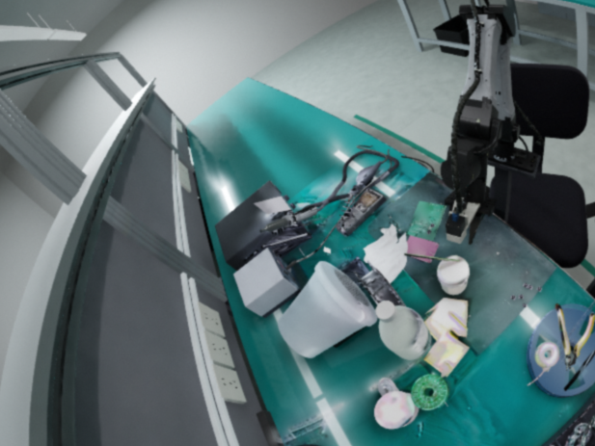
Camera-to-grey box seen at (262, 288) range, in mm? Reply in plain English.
Estimated at 691 mm.
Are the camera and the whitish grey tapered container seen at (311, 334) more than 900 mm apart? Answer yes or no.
No.
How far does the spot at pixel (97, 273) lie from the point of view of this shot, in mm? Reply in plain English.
Its depth is about 447 mm.
